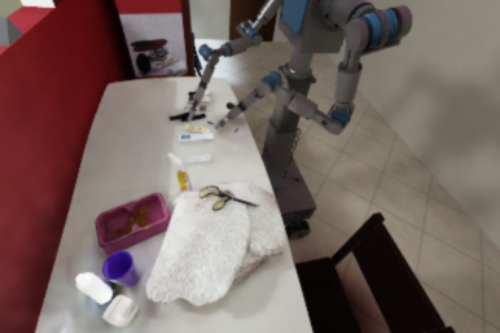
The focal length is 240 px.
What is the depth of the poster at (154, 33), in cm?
161.8
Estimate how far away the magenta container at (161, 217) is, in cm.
97.1
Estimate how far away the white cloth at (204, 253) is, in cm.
87.0
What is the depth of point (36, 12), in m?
1.04
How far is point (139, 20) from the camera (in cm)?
158.9
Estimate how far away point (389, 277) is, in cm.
92.7
